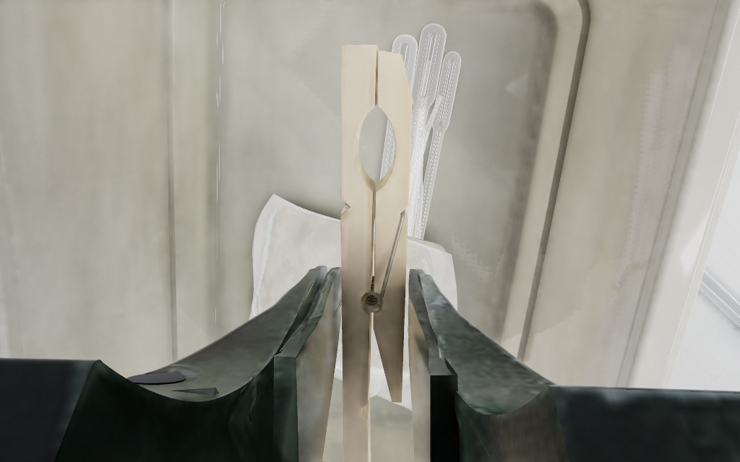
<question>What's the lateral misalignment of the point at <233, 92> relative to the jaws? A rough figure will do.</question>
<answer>Left by 8 cm</answer>
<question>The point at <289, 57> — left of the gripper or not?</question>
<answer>Yep</answer>
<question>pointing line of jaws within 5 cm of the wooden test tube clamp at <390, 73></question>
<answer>Yep</answer>
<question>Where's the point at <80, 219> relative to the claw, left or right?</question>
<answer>Left</answer>
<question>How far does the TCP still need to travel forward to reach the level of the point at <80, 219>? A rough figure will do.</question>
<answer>4 cm</answer>
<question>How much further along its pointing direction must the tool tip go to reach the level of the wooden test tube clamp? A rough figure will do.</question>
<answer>2 cm</answer>
